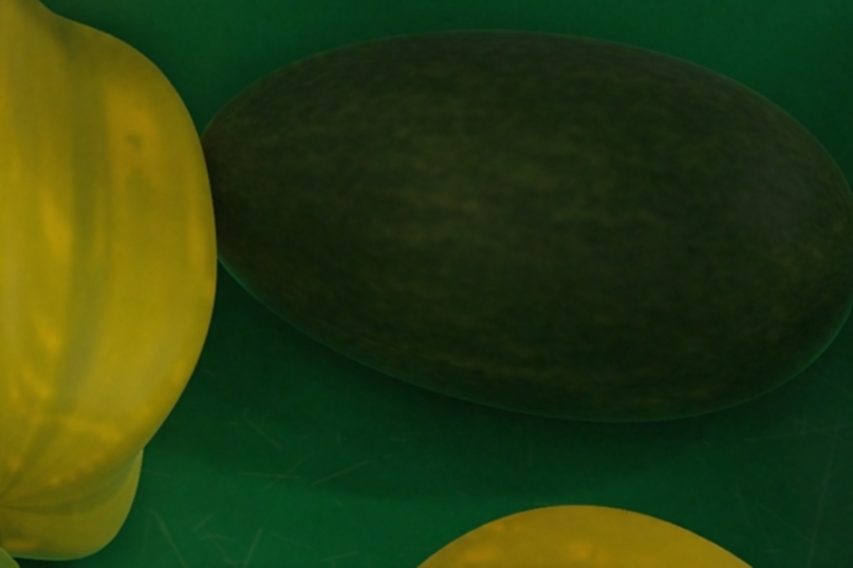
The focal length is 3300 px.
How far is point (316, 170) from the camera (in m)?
0.47
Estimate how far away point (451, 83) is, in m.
0.47
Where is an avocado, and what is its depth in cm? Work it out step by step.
Position in the image: (504, 171)
Edges: (509, 410), (543, 32)
Apparent size = √((543 − 509)² + (410 − 32)²) = 380 px
Physical size ≈ 5.4 cm
Depth = focal length × physical size ÷ apparent size = 3300 × 5.4 ÷ 380 = 46.9 cm
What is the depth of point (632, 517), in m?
0.37
